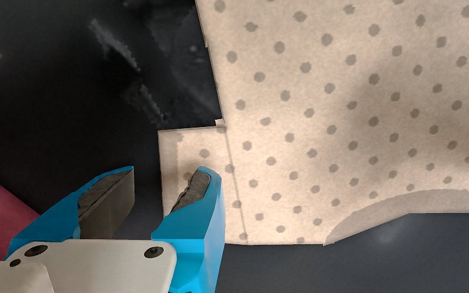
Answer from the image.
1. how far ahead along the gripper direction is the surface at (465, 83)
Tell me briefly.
5.1 cm forward.
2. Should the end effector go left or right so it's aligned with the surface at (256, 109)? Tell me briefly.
Easy: right.
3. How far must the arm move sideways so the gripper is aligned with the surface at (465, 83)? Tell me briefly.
Maybe 23.5 cm to the right.
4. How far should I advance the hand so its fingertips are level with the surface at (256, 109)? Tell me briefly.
Estimated 2.9 cm.
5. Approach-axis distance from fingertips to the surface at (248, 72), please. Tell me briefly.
Close to 2.7 cm.
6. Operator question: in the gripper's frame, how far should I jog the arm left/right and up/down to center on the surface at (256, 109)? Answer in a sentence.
Move the gripper 6.6 cm to the right and 4.8 cm up.
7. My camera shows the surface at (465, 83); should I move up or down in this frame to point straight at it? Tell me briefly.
Shift up, then it points at the surface at (465, 83).
